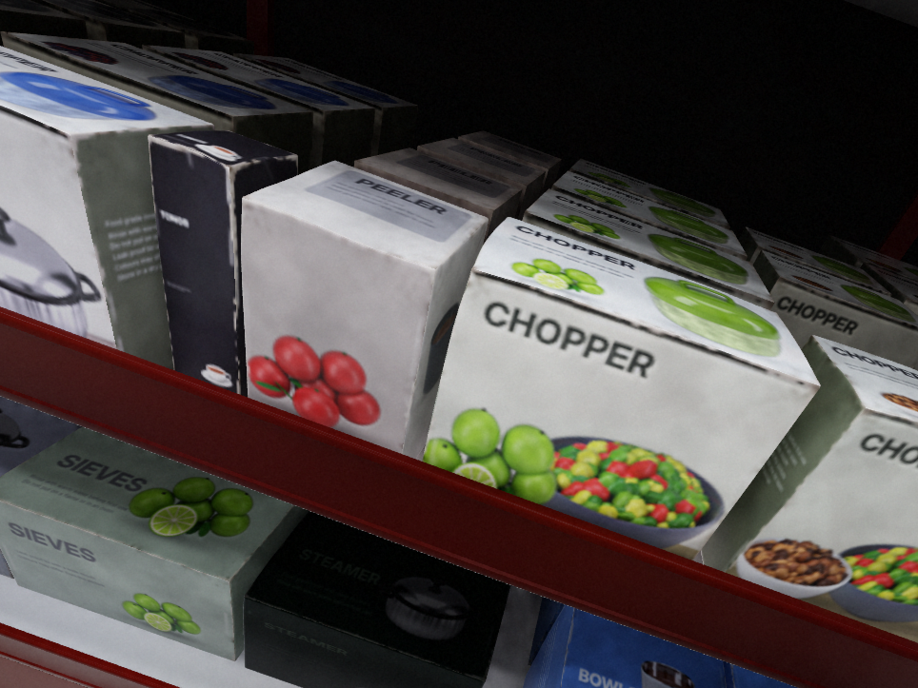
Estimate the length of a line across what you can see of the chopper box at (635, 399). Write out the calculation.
Real size ~ 12.4 cm
Opposite edges: (452, 332), (774, 450)
Size in the image = sqrt((774 - 452)**2 + (450 - 332)**2) = 343 px
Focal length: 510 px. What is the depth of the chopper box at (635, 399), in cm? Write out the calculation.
Depth = focal length * real size / size in the image = 510 * 12.4 / 343 = 18.4 cm
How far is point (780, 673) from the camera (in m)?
0.237
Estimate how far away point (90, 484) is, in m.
0.418
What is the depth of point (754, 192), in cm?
67.6
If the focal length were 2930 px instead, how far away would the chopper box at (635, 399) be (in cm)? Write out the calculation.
Depth = focal length * real size / size in the image = 2930 * 12.4 / 343 = 105.9 cm
